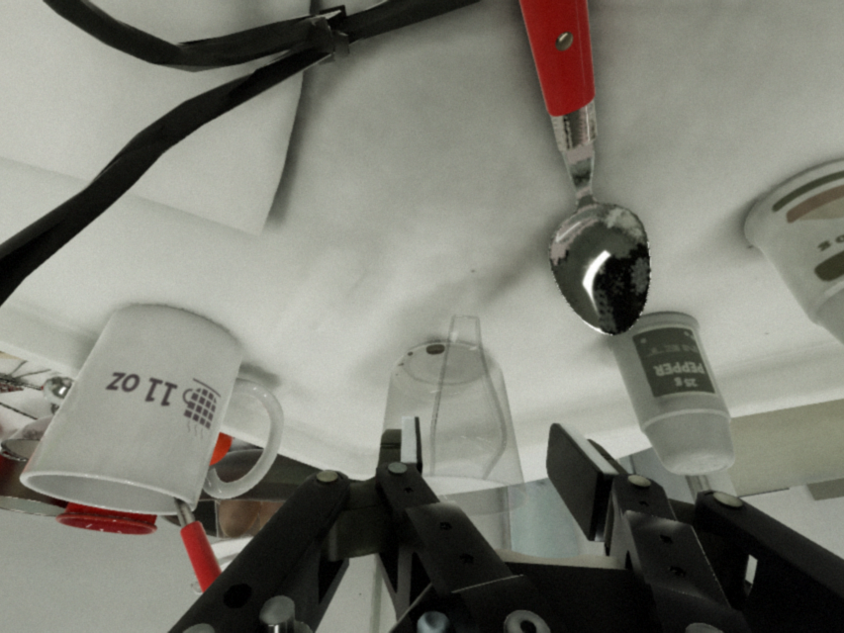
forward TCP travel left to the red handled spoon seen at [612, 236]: 30 millimetres.
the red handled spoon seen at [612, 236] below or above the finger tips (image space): Above.
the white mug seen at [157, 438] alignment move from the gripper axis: Left 148 millimetres; down 17 millimetres.
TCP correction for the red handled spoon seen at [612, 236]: Right 57 millimetres; up 78 millimetres.
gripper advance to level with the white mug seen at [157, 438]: 33 millimetres.
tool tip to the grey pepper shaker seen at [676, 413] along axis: 35 millimetres.
